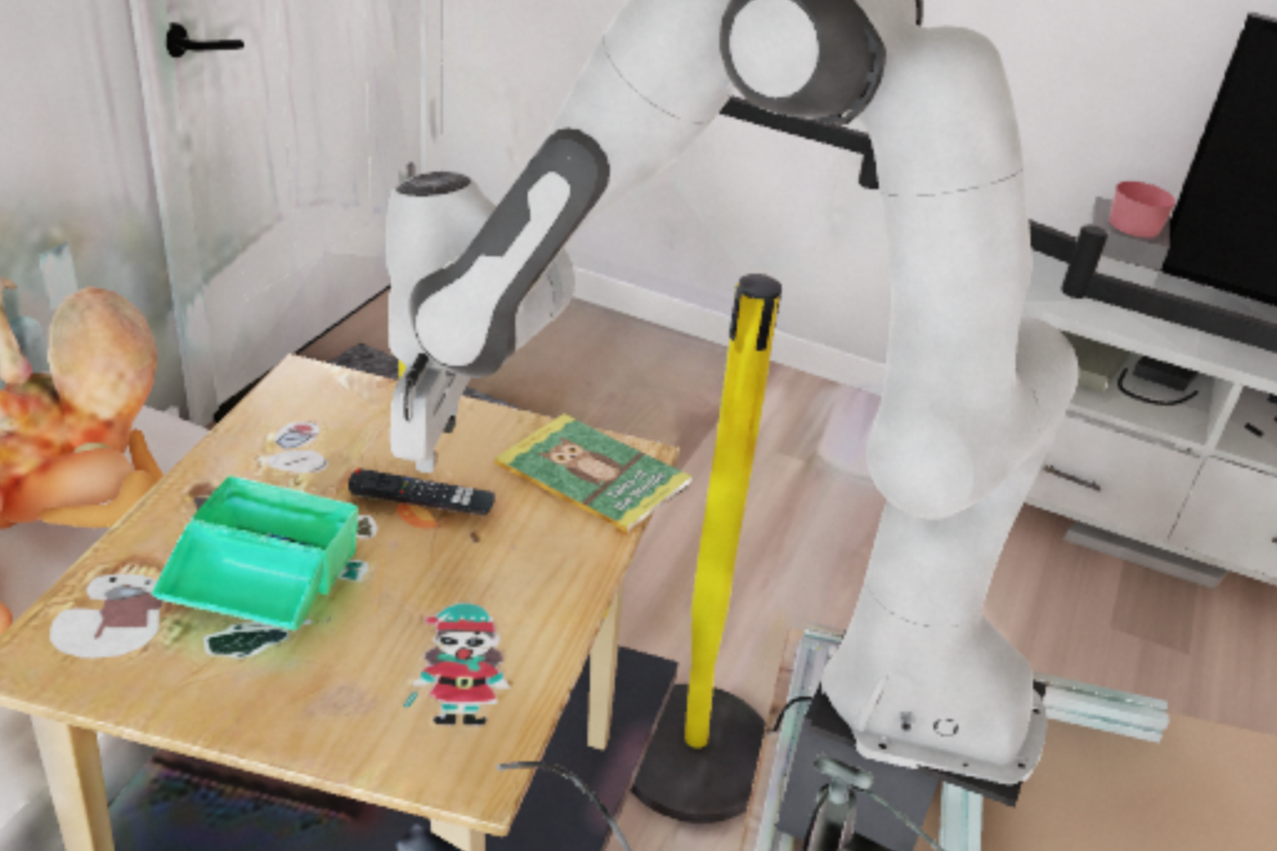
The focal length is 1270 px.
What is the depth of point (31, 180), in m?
2.292
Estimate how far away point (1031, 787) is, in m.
1.480
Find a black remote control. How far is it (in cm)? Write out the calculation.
Position in the image: (379, 486)
Opposite edges: (348, 480), (492, 504)
Size in pixels = √((492 − 348)² + (504 − 480)²) = 146 px
True size ≈ 15.5 cm
Distance from the camera = focal length × true size ÷ size in pixels = 1270 × 15.5 ÷ 146 = 134.8 cm
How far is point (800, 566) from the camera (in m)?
2.927
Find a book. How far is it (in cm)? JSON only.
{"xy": [598, 476], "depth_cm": 145.9}
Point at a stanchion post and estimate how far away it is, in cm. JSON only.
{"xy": [683, 765], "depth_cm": 234.7}
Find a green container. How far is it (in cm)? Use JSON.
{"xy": [225, 556], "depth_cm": 122.9}
